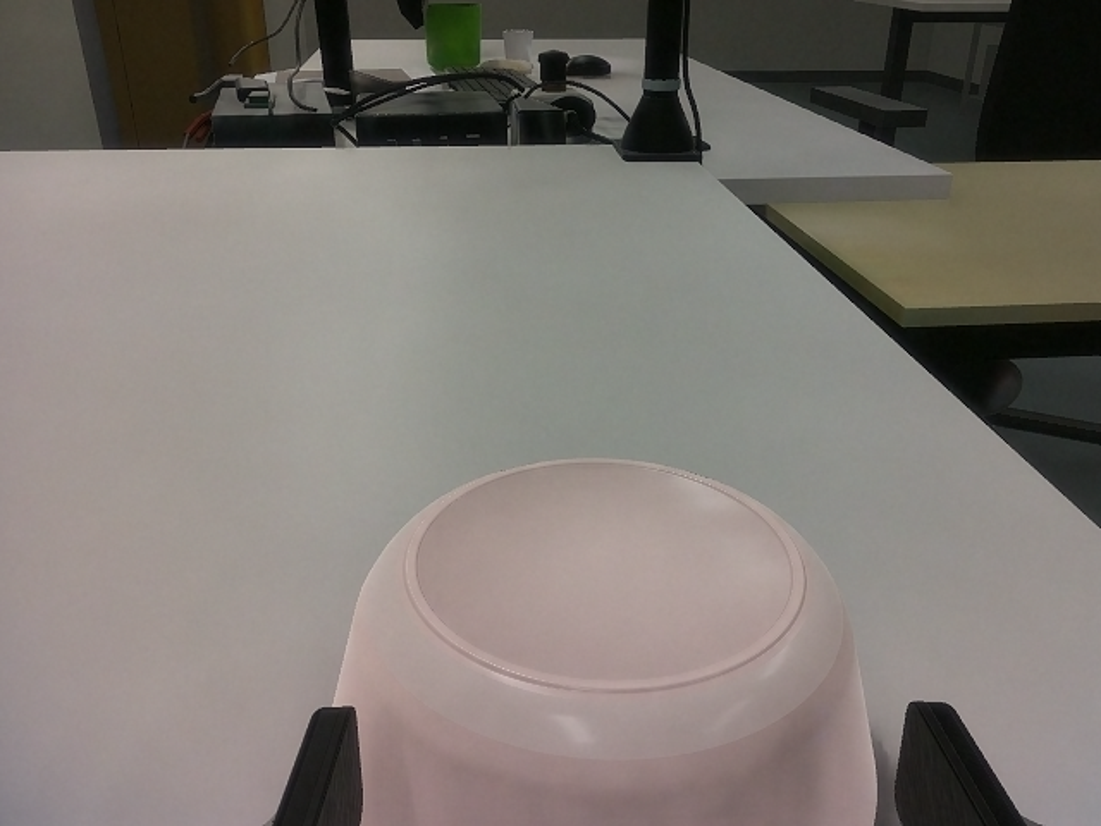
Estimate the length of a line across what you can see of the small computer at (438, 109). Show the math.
Actual size ≈ 15.0 cm
Endpoints: (344, 111), (507, 108)
Size in the image = √((507 − 344)² + (111 − 108)²) = 163 px
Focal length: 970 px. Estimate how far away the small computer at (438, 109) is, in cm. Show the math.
Distance from the camera = focal length × actual size ÷ size in the image = 970 × 15.0 ÷ 163 = 89.3 cm
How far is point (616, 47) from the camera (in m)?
1.975
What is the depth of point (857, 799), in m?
0.180
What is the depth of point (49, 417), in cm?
35.4
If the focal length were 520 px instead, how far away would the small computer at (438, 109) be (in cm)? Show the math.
Distance from the camera = focal length × actual size ÷ size in the image = 520 × 15.0 ÷ 163 = 47.9 cm
